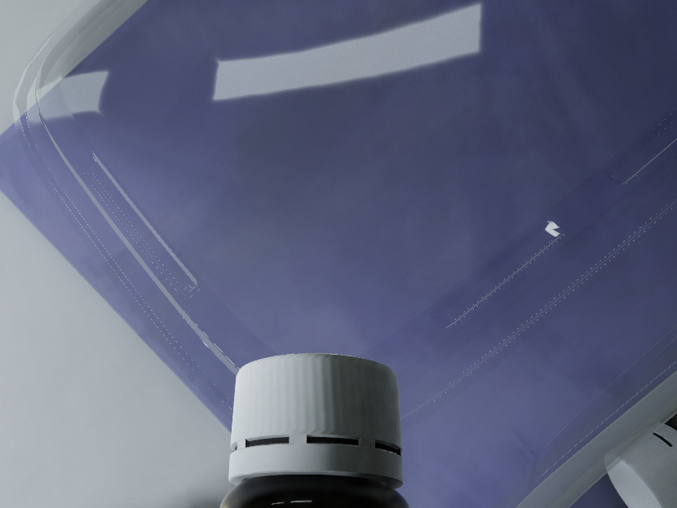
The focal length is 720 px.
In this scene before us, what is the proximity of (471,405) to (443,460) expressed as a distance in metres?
0.015

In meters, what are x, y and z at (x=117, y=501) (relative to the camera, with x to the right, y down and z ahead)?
(-0.056, 0.062, 0.176)

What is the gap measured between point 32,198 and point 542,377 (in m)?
0.143

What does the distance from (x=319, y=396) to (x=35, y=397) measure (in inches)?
5.02

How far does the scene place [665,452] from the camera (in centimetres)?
15.8

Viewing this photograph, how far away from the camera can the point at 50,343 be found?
0.185m

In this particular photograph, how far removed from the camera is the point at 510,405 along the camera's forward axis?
18.3cm

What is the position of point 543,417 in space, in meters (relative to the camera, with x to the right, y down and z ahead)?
(0.051, 0.041, 0.183)

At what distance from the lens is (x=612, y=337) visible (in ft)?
0.616

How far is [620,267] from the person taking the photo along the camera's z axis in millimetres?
192

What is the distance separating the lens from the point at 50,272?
18.9cm

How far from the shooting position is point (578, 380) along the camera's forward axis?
0.607ft

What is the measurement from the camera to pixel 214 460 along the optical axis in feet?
0.589

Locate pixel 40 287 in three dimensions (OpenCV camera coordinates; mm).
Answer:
(-80, 9, 188)

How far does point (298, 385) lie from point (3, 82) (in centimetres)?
16.4

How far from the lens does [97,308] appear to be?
0.615 ft
